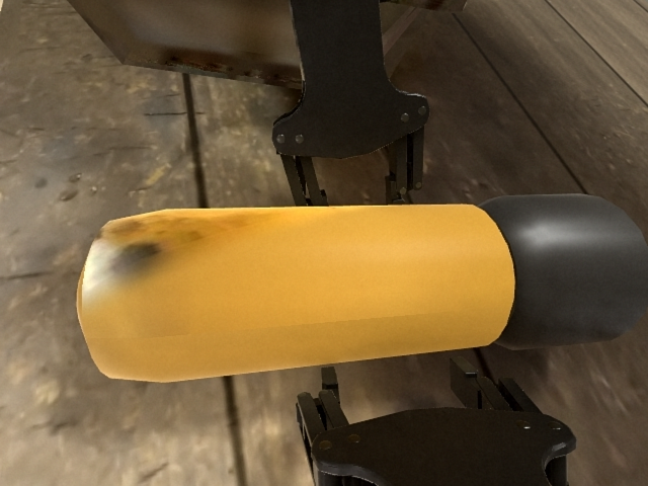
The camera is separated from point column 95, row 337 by 13.3 cm.
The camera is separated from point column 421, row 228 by 16.1 cm.
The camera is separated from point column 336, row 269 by 14.6 cm.
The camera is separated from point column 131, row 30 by 30.9 cm.
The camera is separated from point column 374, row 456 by 11.0 cm.
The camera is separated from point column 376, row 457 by 10.9 cm.
